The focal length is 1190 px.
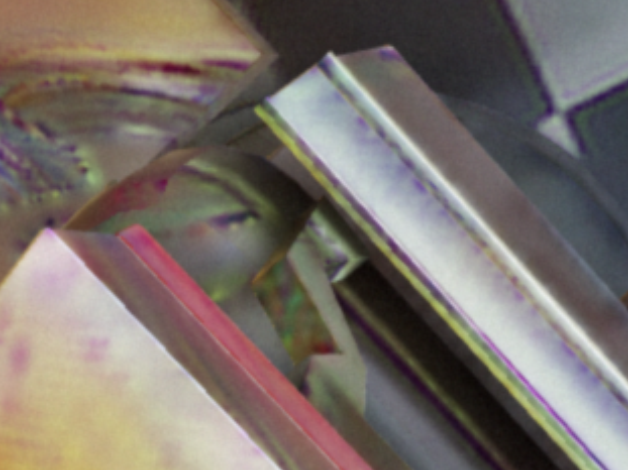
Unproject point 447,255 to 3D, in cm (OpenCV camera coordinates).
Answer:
(4.9, 0.7, 43.6)

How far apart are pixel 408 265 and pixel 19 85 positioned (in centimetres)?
54.3

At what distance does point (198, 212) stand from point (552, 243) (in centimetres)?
17.6

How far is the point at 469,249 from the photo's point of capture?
0.434m

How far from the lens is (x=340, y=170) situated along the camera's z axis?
1.431 feet

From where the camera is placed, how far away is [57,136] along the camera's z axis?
907 millimetres

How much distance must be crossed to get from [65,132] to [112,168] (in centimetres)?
4.3

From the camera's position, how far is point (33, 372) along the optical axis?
0.282 m

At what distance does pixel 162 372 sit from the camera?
0.276m

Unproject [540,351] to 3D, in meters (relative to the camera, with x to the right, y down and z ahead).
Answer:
(0.084, 0.044, 0.439)

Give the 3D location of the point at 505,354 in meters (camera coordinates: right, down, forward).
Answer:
(0.072, 0.045, 0.441)

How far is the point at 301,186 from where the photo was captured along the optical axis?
1.720 ft

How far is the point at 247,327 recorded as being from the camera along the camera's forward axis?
439 millimetres

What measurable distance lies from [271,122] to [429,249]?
0.074 m

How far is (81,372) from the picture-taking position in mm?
280

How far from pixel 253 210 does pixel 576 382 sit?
13.8 centimetres

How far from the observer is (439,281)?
43.9cm
